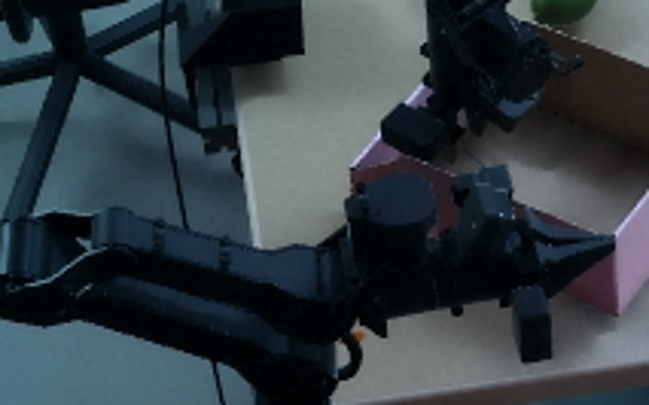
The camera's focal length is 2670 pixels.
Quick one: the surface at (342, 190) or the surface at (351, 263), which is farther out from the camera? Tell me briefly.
The surface at (342, 190) lies farther out.
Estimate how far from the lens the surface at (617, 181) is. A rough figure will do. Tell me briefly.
Looks like 9 feet.
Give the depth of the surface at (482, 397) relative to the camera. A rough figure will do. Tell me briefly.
8 feet from the camera.
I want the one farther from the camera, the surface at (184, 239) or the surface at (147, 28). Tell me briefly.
The surface at (147, 28), by depth.
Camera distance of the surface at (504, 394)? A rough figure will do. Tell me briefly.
The camera is 8 feet from the surface at (504, 394).
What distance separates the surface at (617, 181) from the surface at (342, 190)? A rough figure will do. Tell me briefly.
Estimated: 1 foot.
